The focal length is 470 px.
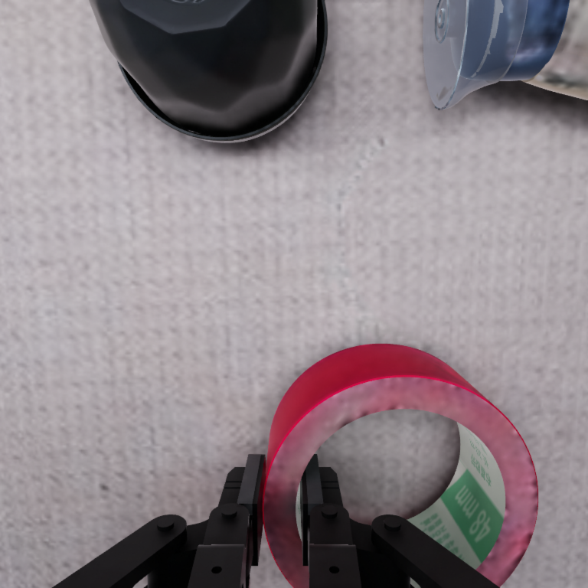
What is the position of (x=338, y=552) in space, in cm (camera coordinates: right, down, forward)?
(1.1, 6.6, 12.0)

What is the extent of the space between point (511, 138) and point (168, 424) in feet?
0.655

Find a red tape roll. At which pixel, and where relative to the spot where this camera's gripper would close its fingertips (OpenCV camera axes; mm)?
(500, 534), offset (79, 13, -12)

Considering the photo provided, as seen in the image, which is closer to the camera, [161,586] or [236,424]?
[161,586]

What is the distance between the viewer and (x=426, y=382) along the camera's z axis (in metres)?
0.162

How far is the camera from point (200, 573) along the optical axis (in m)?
0.113

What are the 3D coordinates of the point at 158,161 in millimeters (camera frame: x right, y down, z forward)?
(-58, -57, 203)

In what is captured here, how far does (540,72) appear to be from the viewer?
0.168m

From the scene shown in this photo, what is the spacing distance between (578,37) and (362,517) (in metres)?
0.214

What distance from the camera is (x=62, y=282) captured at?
21.0 centimetres

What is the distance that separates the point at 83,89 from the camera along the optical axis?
19.8 cm

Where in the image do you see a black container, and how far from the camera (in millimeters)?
(277,121), 182 millimeters

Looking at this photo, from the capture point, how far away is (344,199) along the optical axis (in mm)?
205

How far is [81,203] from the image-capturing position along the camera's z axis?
0.673 ft

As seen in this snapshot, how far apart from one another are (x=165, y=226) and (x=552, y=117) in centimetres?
17.3

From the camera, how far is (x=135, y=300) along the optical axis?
21.1cm

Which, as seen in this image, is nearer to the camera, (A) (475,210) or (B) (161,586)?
(B) (161,586)

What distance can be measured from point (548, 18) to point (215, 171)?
0.433ft
